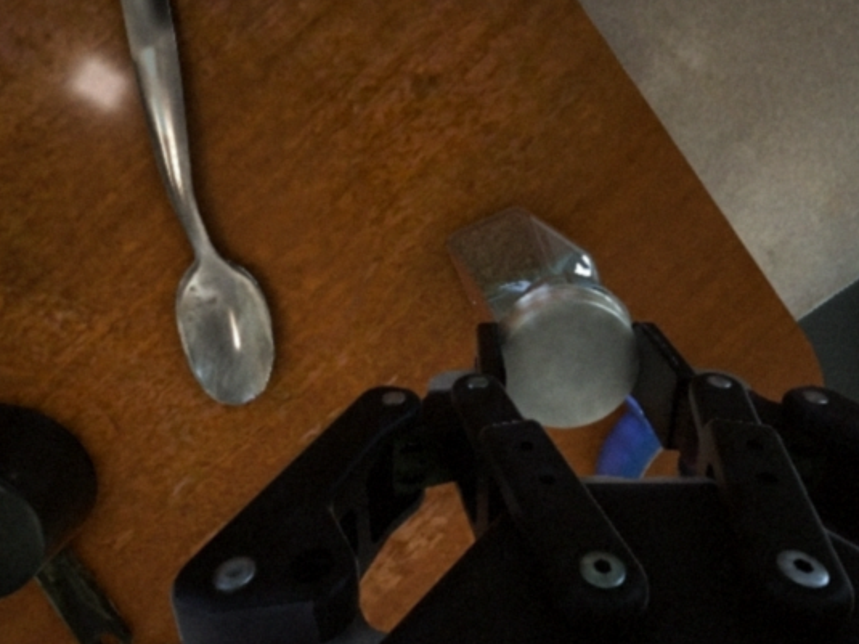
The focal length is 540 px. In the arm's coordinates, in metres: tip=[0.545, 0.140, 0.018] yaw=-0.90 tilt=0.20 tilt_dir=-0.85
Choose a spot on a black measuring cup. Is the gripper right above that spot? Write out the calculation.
Black measuring cup: at (53, 498)
Going straight down, the gripper lands at: (553, 337)
Offset right in the image ≈ -0.197 m
Offset up in the image ≈ -0.095 m
Image right, in the arm's axes = (cos(yaw), sin(yaw)) = (cos(-0.90), sin(-0.90)) = (0.622, -0.783)
Image up, in the arm's axes = (-sin(yaw), cos(yaw)) = (0.783, 0.622)
Move = offset right × image right + offset up × image up = -0.197 × (0.622, -0.783) + (-0.095) × (0.783, 0.622) = (-0.197, 0.095) m
Target = tip + move = (0.545, 0.140) + (-0.197, 0.095) = (0.348, 0.235) m
Distance to move = √((-0.197)² + 0.095²) = 0.219 m
Lined up (within 0.02 m)? 0.219 ≥ 0.02, so no
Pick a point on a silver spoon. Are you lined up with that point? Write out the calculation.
Silver spoon: at (236, 374)
Going straight down, the gripper lands at: (553, 337)
Offset right in the image ≈ -0.119 m
Offset up in the image ≈ -0.050 m
Image right, in the arm's axes = (cos(yaw), sin(yaw)) = (cos(-0.90), sin(-0.90)) = (0.622, -0.783)
Image up, in the arm's axes = (-sin(yaw), cos(yaw)) = (0.783, 0.622)
Move = offset right × image right + offset up × image up = -0.119 × (0.622, -0.783) + (-0.050) × (0.783, 0.622) = (-0.113, 0.062) m
Target = tip + move = (0.545, 0.140) + (-0.113, 0.062) = (0.432, 0.202) m
Distance to move = √((-0.113)² + 0.062²) = 0.129 m
Lined up (within 0.02 m)? 0.129 ≥ 0.02, so no
